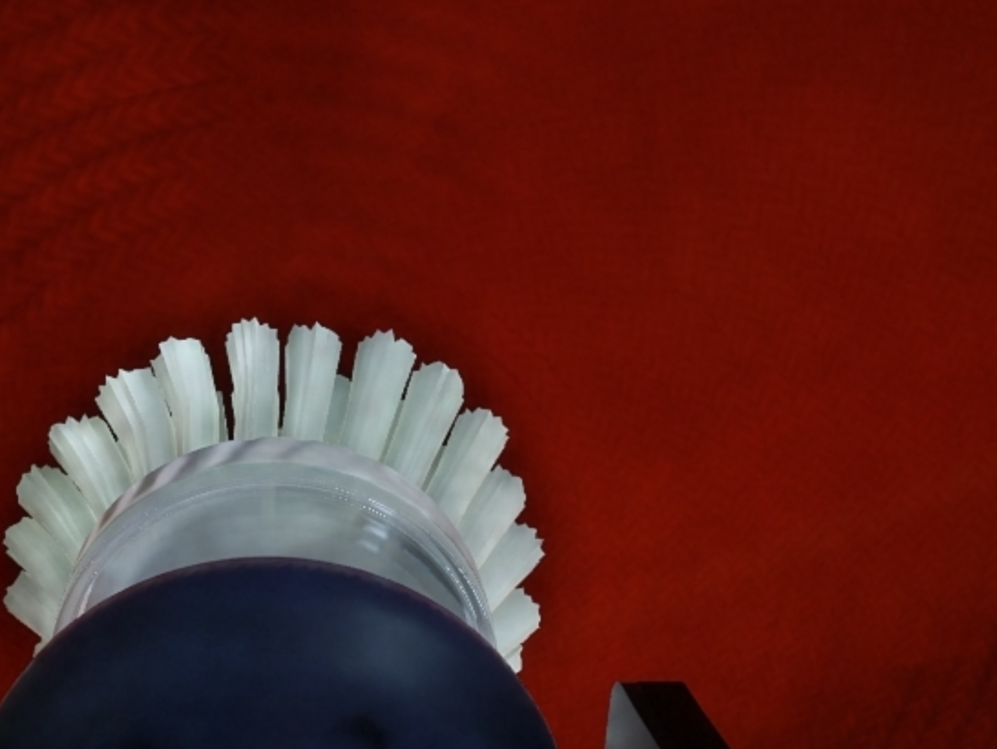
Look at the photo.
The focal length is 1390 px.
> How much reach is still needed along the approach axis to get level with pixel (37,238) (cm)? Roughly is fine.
5cm.
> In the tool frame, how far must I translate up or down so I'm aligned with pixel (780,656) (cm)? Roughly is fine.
2cm down.
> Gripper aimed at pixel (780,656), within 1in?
No.
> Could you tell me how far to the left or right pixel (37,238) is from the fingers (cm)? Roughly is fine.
3cm left.
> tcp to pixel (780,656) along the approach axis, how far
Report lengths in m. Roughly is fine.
0.05m.
